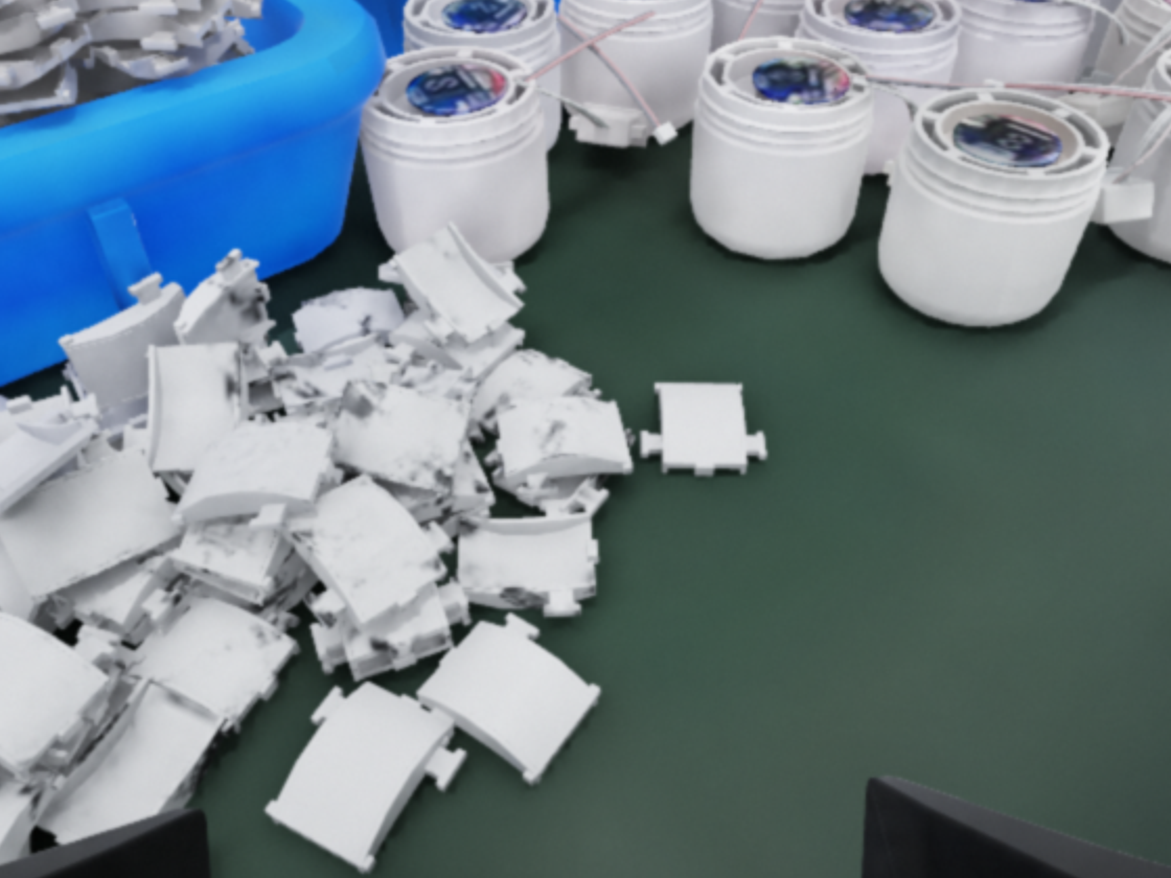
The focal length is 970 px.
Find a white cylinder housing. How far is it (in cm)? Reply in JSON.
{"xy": [983, 193], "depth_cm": 24.9}
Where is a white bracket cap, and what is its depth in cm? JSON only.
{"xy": [686, 423], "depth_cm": 24.3}
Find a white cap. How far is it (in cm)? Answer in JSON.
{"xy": [19, 471], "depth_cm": 19.6}
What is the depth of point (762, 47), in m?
0.304
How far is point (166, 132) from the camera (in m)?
0.225
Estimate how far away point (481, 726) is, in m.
0.185
